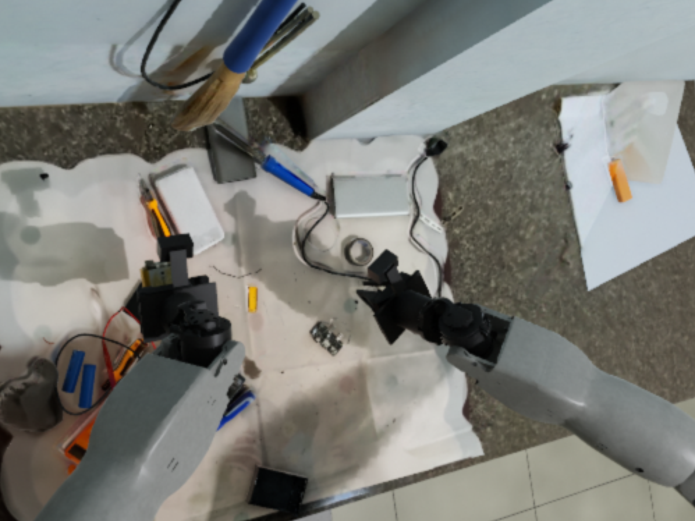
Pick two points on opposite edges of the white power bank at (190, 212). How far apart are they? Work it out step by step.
Physical size ≈ 13.3 cm
Edge pixels: (171, 172), (208, 247)
Size in the image = √((208 − 171)² + (247 − 172)²) = 84 px
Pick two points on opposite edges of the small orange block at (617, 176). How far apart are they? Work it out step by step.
Physical size ≈ 9.2 cm
Edge pixels: (613, 160), (625, 201)
Size in the image = √((625 − 613)² + (201 − 160)²) = 43 px
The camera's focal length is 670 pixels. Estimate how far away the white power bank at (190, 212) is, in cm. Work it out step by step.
Depth = focal length × physical size ÷ size in the image = 670 × 13.3 ÷ 84 = 106.1 cm
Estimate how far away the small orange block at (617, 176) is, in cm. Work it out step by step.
Depth = focal length × physical size ÷ size in the image = 670 × 9.2 ÷ 43 = 143.3 cm
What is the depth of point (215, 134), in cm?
111.6
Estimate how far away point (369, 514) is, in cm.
197.6
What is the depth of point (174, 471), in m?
0.685
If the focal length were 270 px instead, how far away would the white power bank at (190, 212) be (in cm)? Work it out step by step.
Depth = focal length × physical size ÷ size in the image = 270 × 13.3 ÷ 84 = 42.8 cm
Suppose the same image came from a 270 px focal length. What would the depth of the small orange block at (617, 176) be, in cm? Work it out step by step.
Depth = focal length × physical size ÷ size in the image = 270 × 9.2 ÷ 43 = 57.8 cm
